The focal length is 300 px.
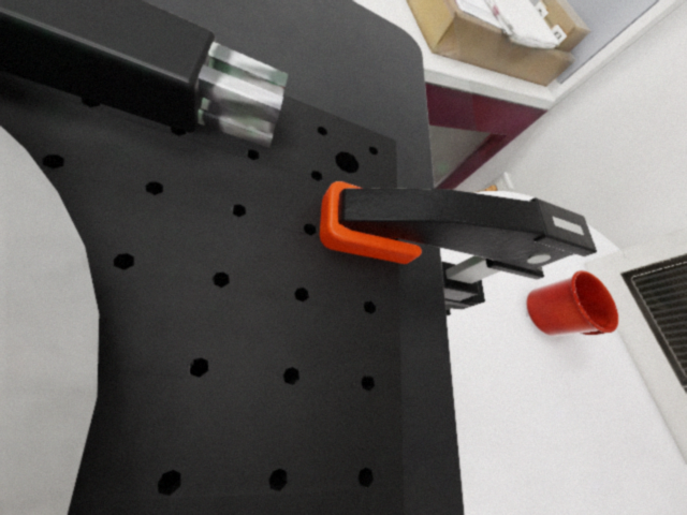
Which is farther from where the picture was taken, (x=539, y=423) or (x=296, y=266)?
(x=539, y=423)

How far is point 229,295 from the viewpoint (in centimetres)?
9.2

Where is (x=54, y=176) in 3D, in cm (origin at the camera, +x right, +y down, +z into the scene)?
(-8.2, -2.3, 8.5)

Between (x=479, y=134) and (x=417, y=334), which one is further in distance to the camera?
(x=479, y=134)

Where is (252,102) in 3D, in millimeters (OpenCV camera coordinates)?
(-31, -52, 102)

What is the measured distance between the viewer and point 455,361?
0.385 meters

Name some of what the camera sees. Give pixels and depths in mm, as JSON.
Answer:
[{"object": "clamp", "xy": [411, 211], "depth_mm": 106}, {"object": "long carton", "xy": [510, 56], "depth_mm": 737}, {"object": "white paper packet", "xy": [479, 12], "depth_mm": 643}]

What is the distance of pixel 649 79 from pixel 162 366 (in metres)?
1.127

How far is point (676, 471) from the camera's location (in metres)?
0.472

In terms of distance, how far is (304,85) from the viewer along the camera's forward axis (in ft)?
0.535

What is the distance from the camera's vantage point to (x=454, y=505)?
0.354ft

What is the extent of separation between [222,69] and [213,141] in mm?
25

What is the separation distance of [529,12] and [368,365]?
1010 mm

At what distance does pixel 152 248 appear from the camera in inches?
3.49

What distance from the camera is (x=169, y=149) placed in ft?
0.336

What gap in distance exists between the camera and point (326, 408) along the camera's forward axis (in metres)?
0.091

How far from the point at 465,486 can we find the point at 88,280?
1.330 feet

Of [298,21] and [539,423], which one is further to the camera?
[539,423]
